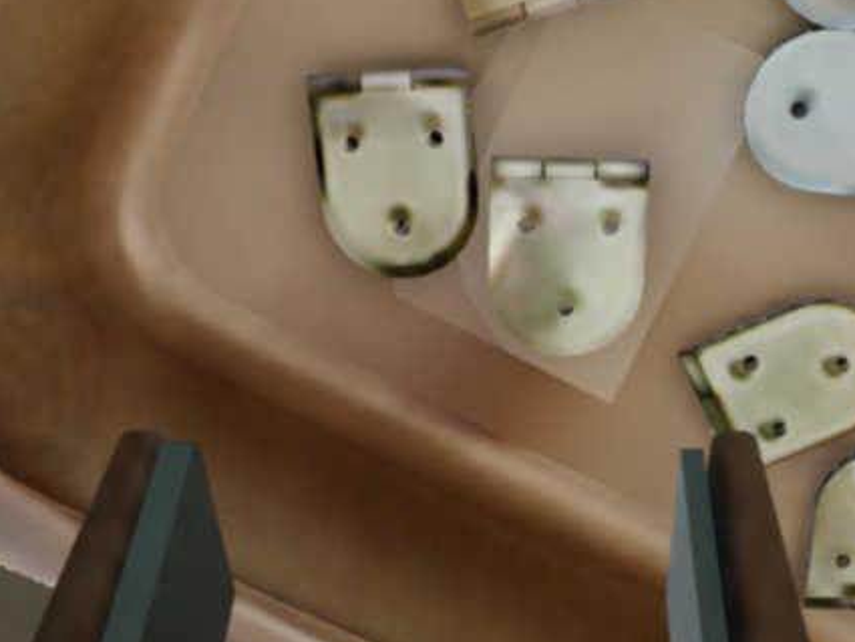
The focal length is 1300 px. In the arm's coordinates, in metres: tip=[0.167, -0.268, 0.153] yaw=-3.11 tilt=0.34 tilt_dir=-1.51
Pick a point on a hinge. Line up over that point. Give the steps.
Hinge: at (355, 212)
Going straight down, the gripper lands at: (506, 134)
Offset right in the image ≈ -0.031 m
Offset up in the image ≈ -0.015 m
Image right, in the arm's axes = (cos(yaw), sin(yaw)) = (cos(-3.11), sin(-3.11)) = (-1.000, -0.032)
Image up, in the arm's axes = (-sin(yaw), cos(yaw)) = (0.032, -1.000)
Move = offset right · image right + offset up · image up = -0.031 · (-1.000, -0.032) + (-0.015) · (0.032, -1.000) = (0.031, 0.016) m
Target = tip + move = (0.167, -0.268) + (0.031, 0.016) = (0.198, -0.252) m
Distance to move = √(0.031² + 0.016²) = 0.035 m
Lined up already (within 0.02 m)? 0.035 ≥ 0.02, so no
